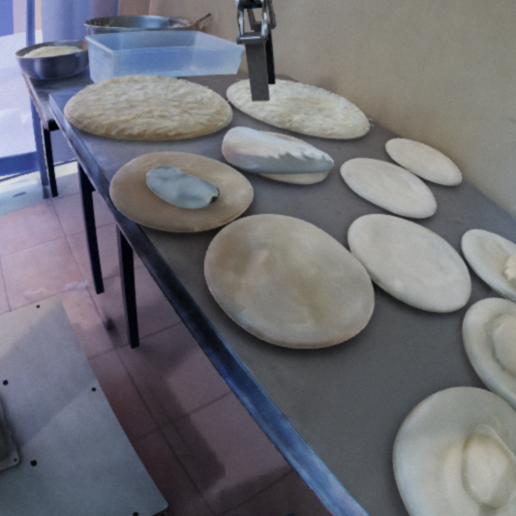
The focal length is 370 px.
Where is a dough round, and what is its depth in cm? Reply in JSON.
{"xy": [168, 217], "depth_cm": 34.0}
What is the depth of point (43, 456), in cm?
54.4
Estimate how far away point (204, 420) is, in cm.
98.7
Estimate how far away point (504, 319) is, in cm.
30.3
